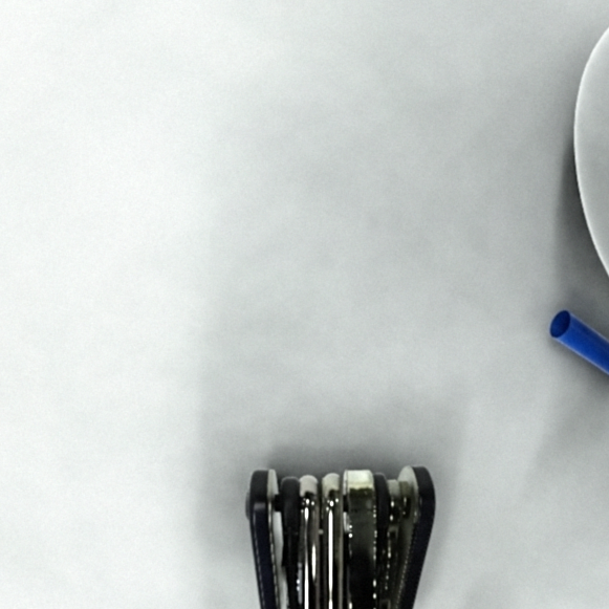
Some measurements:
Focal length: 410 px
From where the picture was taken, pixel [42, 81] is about 8.3 centimeters away.
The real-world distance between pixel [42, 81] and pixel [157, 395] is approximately 9.1 centimeters.
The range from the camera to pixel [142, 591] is 11.6 centimeters.
